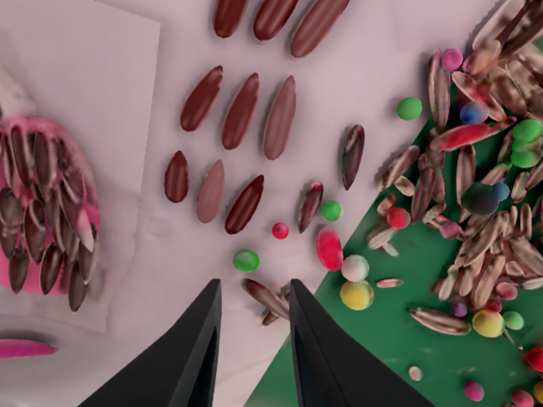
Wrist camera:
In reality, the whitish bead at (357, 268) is 1.1 centimetres wide.
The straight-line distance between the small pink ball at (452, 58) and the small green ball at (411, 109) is 1.9 centimetres.
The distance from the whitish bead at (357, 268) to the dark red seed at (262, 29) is 9.7 centimetres.
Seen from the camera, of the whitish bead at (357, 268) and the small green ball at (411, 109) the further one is the whitish bead.
